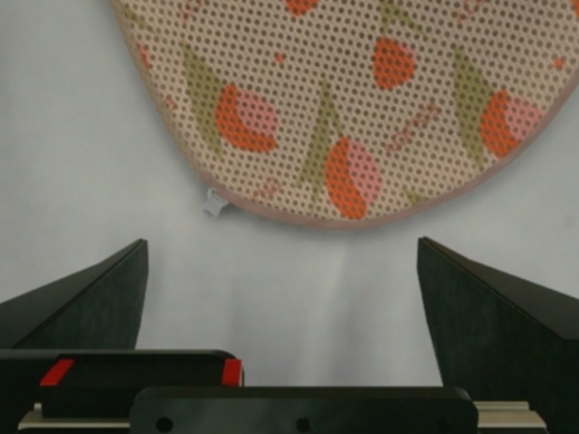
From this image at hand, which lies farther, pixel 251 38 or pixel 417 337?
pixel 417 337

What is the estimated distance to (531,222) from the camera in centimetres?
24.5

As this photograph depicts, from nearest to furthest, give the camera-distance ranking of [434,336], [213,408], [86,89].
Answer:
[213,408] → [434,336] → [86,89]

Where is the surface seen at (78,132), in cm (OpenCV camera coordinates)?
(-10.5, -4.2, 24.7)

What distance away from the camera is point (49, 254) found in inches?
10.42

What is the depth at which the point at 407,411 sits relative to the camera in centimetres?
7.3

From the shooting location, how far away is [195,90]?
0.207 metres

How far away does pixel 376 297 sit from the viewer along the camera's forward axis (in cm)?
25.9

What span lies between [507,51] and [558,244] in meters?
0.102

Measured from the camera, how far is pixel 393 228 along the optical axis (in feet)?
0.819

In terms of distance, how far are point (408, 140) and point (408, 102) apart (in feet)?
0.049

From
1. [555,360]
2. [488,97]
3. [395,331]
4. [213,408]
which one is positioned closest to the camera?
[213,408]

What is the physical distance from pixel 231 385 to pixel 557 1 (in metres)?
0.189

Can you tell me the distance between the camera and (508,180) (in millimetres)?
240

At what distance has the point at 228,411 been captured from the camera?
72 millimetres

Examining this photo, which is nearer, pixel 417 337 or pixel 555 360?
pixel 555 360

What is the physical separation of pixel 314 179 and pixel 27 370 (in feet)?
0.485

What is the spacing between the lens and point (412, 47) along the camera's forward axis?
0.198 meters

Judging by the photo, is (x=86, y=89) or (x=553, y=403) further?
(x=86, y=89)

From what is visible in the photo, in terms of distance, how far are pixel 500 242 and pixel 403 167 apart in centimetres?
7.5

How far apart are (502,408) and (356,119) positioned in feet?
0.468

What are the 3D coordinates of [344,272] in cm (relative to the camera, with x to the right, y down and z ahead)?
(2.8, 2.8, 25.7)

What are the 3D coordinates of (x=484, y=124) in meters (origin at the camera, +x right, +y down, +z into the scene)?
(0.077, -0.037, 0.203)
